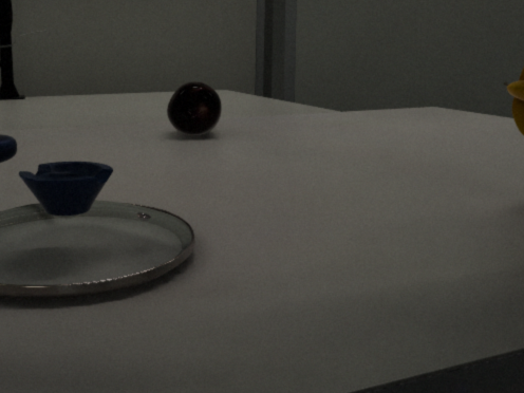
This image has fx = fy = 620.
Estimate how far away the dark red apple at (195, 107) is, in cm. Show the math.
True size ≈ 7.5 cm
Opposite edges: (183, 132), (207, 85)
Apparent size = sqrt((207 - 183)^2 + (132 - 85)^2) = 53 px
Depth = focal length * true size / apparent size = 620 * 7.5 / 53 = 87.7 cm
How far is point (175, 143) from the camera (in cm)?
83.6
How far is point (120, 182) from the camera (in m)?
0.61
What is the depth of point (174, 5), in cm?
171.0
